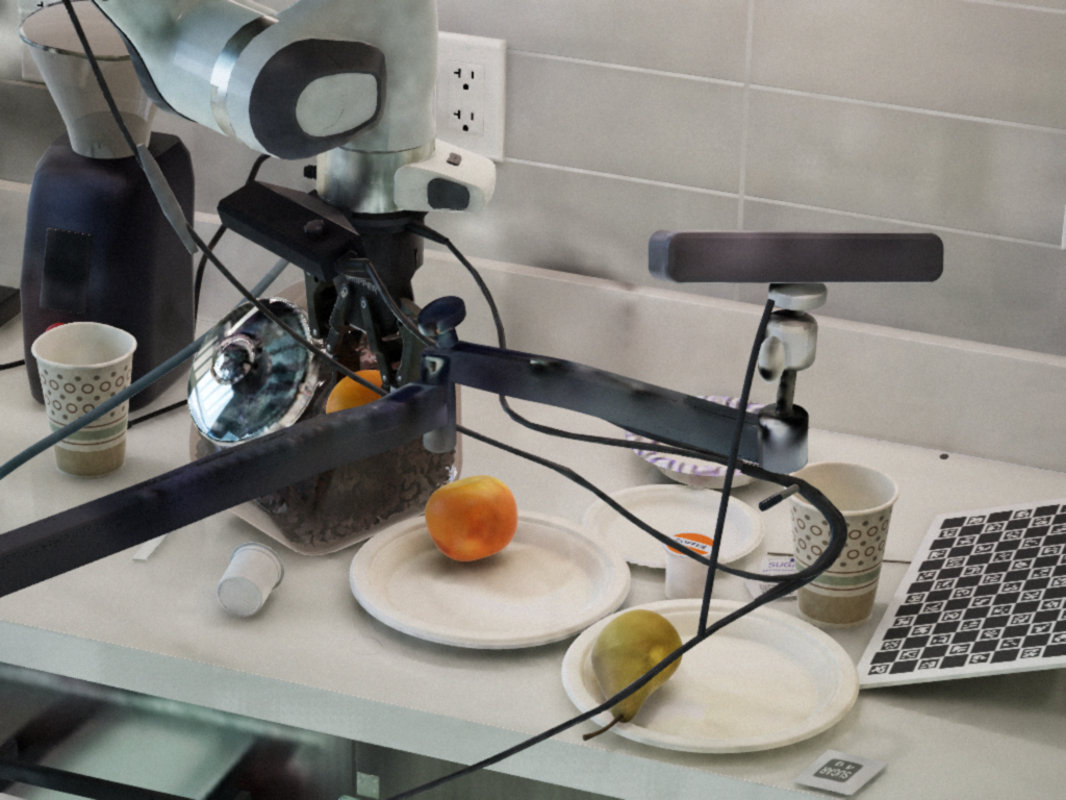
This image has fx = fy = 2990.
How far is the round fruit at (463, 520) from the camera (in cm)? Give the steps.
Real size ≈ 7.4 cm
Edges: (429, 532), (516, 503)
Size in the image = √((516 − 429)² + (532 − 503)²) = 92 px
Distance from the camera = focal length × real size ÷ size in the image = 2990 × 7.4 ÷ 92 = 240.5 cm
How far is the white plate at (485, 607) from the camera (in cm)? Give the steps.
Real size ≈ 22.2 cm
Edges: (351, 587), (629, 569)
Size in the image = √((629 − 351)² + (587 − 569)²) = 279 px
Distance from the camera = focal length × real size ÷ size in the image = 2990 × 22.2 ÷ 279 = 237.9 cm
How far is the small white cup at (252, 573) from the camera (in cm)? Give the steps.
Real size ≈ 6.1 cm
Edges: (233, 614), (267, 545)
Size in the image = √((267 − 233)² + (614 − 545)²) = 77 px
Distance from the camera = focal length × real size ÷ size in the image = 2990 × 6.1 ÷ 77 = 236.9 cm
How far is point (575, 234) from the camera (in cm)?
271.1
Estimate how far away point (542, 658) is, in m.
2.302
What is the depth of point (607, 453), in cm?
262.8
